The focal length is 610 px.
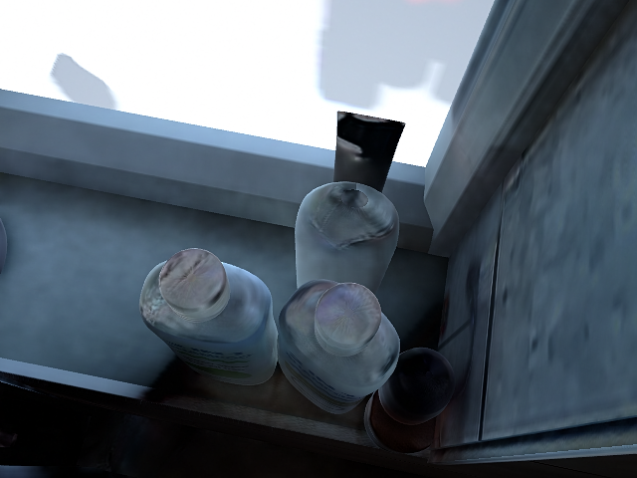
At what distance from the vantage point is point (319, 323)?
0.875ft

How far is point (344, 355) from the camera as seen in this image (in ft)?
0.927

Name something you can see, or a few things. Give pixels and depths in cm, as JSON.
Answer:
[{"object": "shampoo bottles", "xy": [200, 293], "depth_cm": 27.0}, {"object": "shampoo bottle", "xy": [316, 355], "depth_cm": 29.3}]

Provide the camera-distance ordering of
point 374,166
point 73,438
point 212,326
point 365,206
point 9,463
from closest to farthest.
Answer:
point 212,326 → point 365,206 → point 374,166 → point 9,463 → point 73,438

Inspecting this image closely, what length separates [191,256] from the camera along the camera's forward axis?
0.906ft

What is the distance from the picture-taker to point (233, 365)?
36.2 cm

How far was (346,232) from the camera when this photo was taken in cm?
32.2

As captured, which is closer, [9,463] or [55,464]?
[9,463]

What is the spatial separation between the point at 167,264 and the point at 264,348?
96mm

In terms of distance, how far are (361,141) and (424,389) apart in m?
0.141

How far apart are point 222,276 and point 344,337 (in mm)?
61

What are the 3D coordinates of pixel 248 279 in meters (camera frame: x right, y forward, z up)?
(-0.035, 0.304, -0.020)

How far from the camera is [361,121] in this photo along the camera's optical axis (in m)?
0.305

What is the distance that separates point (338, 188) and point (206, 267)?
0.084 meters

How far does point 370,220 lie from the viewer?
31.6cm

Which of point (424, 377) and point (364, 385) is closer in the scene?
point (364, 385)

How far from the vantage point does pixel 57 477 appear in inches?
20.23

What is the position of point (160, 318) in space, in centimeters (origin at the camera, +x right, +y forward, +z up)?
(-7.6, 29.6, -3.8)
